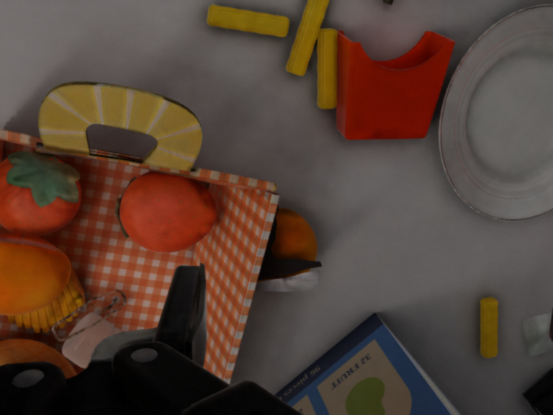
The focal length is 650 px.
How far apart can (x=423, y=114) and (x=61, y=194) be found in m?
0.24

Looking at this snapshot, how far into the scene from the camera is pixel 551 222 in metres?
0.53

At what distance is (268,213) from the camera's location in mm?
363

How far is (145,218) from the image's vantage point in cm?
38.7

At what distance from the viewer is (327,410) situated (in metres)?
0.47

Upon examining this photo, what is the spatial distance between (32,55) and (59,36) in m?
0.02

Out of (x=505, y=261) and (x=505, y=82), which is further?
(x=505, y=261)

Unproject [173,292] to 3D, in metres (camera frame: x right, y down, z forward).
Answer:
(-0.022, 0.018, 0.138)

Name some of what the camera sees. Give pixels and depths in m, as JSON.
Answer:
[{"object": "toy fry", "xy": [487, 335], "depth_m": 0.535}, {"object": "red toy fruit", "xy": [191, 215], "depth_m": 0.390}]

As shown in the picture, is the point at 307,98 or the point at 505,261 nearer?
the point at 307,98

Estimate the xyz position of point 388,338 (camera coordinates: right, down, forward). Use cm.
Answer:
(8.3, 9.7, 48.2)

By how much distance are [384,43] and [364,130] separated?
0.06 m

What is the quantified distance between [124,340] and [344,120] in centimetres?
33.2

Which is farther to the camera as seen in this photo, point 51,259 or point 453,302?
point 453,302

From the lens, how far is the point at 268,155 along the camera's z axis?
0.46 m

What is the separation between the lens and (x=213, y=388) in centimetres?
10.1

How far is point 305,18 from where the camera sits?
16.64 inches

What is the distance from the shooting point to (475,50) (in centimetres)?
43.4
